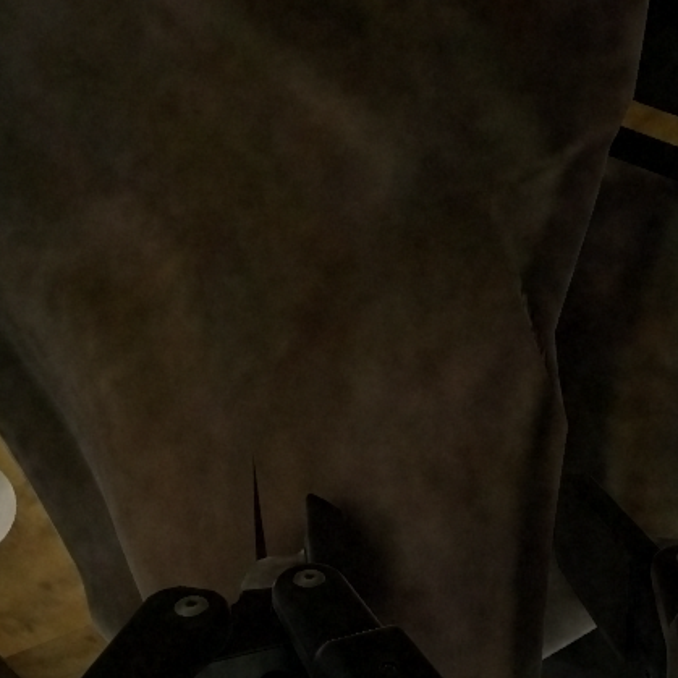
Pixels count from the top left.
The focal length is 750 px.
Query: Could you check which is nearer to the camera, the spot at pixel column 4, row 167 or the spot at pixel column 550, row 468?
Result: the spot at pixel column 550, row 468
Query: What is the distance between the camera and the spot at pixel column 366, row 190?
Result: approx. 168 mm
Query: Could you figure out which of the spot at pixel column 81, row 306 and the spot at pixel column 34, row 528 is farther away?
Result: the spot at pixel column 34, row 528
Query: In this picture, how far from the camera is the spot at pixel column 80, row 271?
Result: approx. 215 mm
